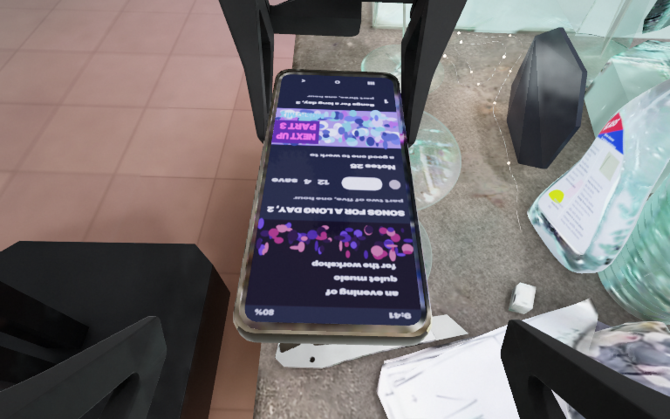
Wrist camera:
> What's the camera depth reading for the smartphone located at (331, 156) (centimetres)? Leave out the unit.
17.7
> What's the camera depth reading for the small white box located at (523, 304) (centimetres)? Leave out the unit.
35.0
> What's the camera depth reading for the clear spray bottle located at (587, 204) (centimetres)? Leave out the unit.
35.0
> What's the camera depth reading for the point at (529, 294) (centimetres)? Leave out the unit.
35.5
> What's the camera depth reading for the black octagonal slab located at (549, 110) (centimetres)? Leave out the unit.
41.1
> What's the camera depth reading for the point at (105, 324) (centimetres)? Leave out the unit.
88.0
